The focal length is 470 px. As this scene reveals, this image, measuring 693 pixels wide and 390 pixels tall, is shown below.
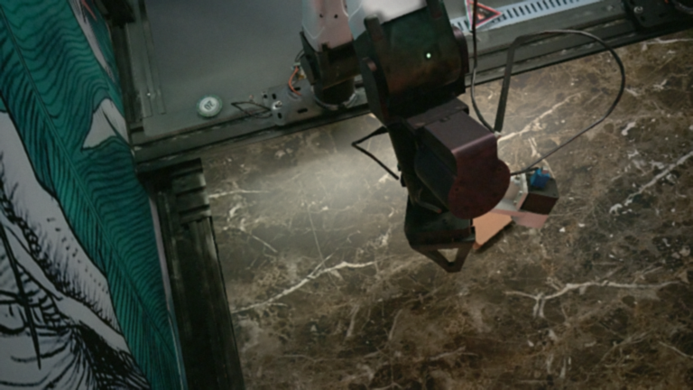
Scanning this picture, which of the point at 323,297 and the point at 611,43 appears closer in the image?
the point at 323,297

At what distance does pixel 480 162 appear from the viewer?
35.8cm

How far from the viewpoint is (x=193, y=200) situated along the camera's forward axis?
0.69 meters

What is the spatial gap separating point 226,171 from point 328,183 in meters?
0.15

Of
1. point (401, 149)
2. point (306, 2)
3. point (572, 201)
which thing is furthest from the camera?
point (572, 201)

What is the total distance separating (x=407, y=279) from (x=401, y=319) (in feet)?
0.17

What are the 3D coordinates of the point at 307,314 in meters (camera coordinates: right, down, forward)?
(-0.051, 0.155, 0.616)

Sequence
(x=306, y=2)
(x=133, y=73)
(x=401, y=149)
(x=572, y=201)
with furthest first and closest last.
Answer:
(x=133, y=73) > (x=572, y=201) > (x=306, y=2) > (x=401, y=149)

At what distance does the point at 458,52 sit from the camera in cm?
38.4

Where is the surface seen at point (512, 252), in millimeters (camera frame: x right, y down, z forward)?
(226, 78, 645)

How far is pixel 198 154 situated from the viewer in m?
0.70

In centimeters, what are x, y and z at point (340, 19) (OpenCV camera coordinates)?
(-0.7, -20.5, 55.3)

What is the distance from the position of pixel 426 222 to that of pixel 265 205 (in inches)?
10.89

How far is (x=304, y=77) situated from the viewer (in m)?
0.75

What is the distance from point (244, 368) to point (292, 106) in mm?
374

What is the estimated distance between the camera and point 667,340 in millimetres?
600

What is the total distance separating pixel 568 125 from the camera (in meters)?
0.72

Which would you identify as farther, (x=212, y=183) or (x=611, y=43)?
(x=611, y=43)

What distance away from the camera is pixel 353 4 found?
0.38 metres

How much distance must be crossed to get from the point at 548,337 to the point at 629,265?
0.503 feet

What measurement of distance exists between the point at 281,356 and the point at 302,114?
1.127 feet

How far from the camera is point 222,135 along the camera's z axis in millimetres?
716
